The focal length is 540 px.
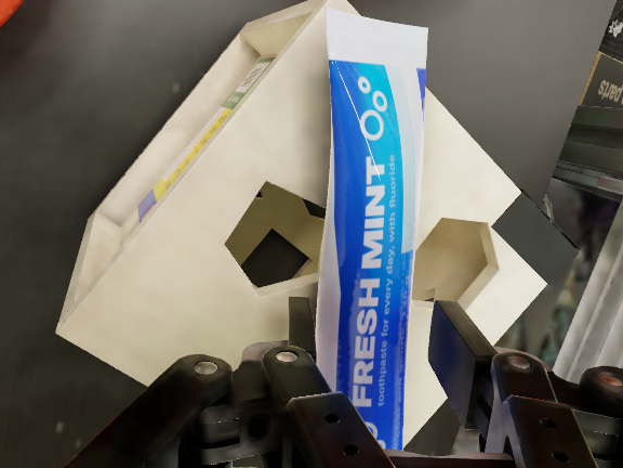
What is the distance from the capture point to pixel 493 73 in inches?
13.81

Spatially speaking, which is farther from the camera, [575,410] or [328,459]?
[575,410]

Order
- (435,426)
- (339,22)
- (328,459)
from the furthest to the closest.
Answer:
(435,426) > (339,22) > (328,459)

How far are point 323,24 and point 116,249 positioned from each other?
151 mm

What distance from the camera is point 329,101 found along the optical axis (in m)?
0.17

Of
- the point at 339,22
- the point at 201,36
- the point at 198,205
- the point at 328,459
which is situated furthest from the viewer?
the point at 201,36

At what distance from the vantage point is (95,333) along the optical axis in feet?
0.56

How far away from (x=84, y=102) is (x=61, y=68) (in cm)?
2.0

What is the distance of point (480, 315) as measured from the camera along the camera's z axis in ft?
0.71

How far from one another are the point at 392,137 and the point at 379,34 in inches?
1.19

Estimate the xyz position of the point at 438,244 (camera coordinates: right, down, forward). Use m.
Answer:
(0.063, 0.005, 0.274)

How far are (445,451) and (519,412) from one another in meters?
0.36

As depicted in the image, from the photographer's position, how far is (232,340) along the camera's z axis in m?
0.19

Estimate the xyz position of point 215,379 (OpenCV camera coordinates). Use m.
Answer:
(-0.021, 0.031, 0.114)

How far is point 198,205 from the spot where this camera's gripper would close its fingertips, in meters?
0.07

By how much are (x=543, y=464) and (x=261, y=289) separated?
11.7 cm

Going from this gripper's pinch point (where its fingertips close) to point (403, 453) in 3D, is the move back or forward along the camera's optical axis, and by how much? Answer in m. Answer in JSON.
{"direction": "back", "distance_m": 0.073}

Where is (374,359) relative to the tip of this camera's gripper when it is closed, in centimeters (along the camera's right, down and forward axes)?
(0.1, 1.1, -0.2)

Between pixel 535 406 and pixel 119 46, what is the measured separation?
0.26m

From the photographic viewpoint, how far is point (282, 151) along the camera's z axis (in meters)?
0.17

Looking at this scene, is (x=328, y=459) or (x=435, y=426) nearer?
(x=328, y=459)

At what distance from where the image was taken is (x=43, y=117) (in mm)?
272

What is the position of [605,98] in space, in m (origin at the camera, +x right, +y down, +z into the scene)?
(0.248, -0.115, 0.471)

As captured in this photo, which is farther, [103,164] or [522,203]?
[103,164]

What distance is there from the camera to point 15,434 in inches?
12.39

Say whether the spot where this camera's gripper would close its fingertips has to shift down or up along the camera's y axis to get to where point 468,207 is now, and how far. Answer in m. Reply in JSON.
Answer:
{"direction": "up", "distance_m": 0.039}

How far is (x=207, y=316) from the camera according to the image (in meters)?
0.18
